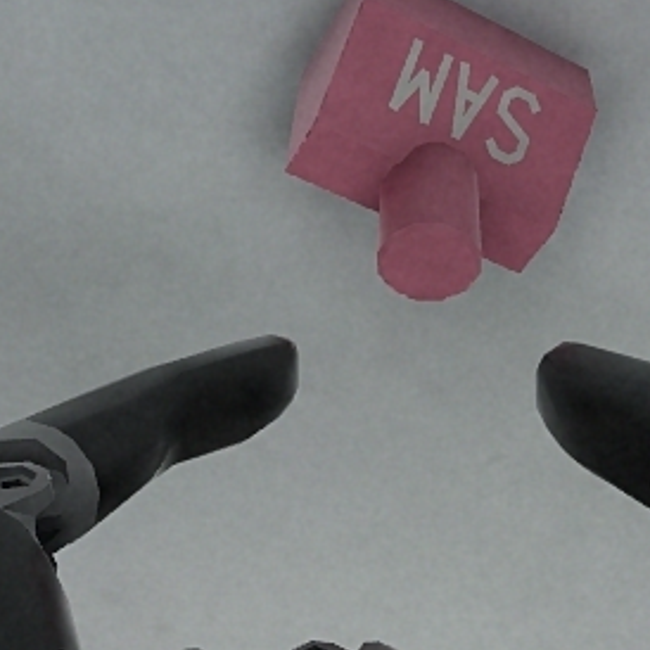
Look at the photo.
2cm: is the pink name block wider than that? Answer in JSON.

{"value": true}

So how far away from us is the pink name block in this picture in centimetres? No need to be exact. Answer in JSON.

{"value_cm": 16}

